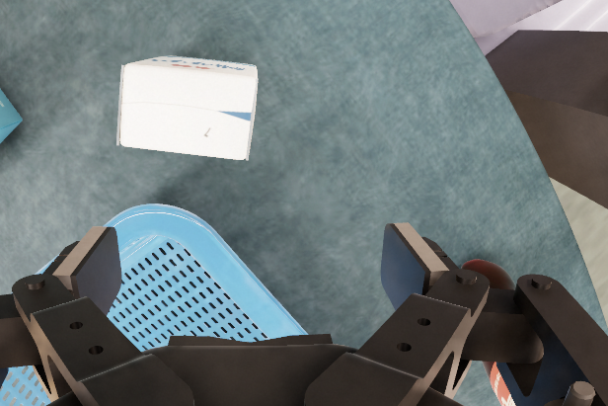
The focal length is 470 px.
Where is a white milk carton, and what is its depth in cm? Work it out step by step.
Location: (192, 120)
Opposite edges: (119, 98), (254, 113)
Size in pixels = sqrt((254 - 119)**2 + (113 - 98)**2) = 136 px
Actual size ~ 6.5 cm
Depth = focal length * actual size / size in pixels = 470 * 6.5 / 136 = 22.5 cm
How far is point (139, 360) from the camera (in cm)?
6.4
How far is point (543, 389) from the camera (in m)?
0.075
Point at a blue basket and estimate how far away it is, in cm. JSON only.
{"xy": [138, 231], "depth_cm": 23.2}
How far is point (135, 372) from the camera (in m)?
0.060
